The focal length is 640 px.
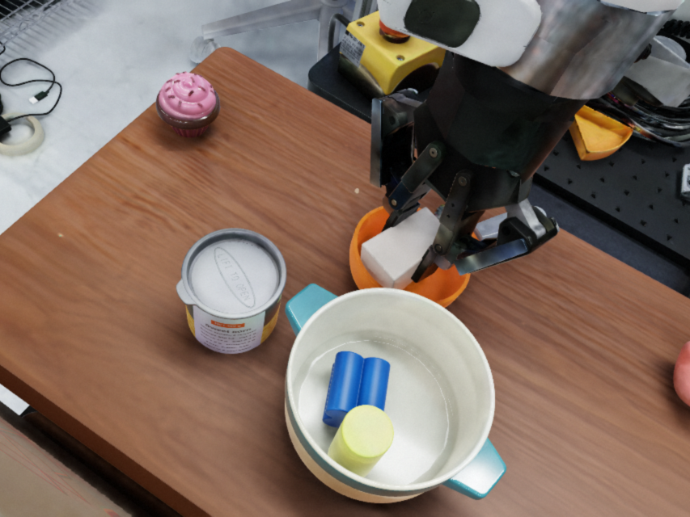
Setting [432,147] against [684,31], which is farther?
[684,31]

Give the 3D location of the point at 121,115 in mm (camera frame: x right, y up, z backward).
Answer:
(-529, 340, -1492)

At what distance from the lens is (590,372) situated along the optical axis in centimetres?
47.1

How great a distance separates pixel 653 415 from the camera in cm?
46.1

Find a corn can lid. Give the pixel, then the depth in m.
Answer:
(213,262), 0.410 m

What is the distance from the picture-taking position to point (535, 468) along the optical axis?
0.426m

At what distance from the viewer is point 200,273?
1.326 feet

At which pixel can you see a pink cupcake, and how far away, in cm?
(190, 119), 49.6 cm

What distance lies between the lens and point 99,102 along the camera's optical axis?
1502 mm

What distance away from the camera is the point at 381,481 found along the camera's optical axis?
1.319 ft

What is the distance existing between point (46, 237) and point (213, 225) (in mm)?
120

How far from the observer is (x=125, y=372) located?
41.5cm

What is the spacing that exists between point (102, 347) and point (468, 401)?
0.244m

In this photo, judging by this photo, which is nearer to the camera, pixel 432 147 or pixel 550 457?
pixel 432 147

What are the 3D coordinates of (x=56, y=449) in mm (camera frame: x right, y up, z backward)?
(-215, -142, -467)

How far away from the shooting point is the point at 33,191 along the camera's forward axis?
4.414ft

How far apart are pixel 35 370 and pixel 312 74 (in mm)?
398

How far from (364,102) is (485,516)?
40.7 cm

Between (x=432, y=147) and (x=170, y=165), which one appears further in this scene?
(x=170, y=165)
